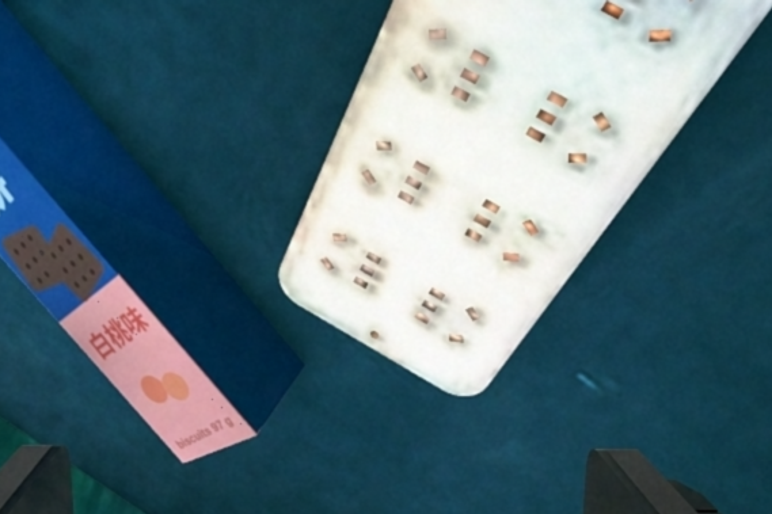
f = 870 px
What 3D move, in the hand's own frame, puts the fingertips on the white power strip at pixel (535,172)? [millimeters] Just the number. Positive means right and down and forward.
[66, -45, 137]
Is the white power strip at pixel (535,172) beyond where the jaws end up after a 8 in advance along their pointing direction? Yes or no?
no
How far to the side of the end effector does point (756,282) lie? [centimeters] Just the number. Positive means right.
14.4
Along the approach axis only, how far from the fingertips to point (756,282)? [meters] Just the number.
0.151
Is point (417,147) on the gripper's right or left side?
right
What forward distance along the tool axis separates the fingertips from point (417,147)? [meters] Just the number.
0.150
